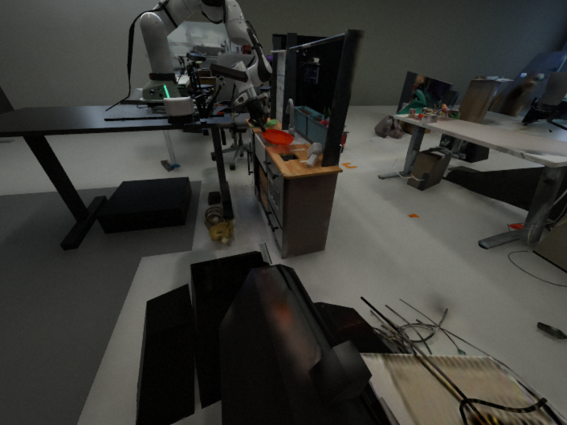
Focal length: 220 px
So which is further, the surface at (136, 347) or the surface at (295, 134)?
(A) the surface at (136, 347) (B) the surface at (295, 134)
B

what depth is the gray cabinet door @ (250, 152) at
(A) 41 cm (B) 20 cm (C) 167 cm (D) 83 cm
C

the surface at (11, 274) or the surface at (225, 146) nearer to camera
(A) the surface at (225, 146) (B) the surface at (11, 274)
B

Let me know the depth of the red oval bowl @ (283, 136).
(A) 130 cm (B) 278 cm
A

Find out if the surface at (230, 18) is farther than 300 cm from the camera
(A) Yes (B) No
B

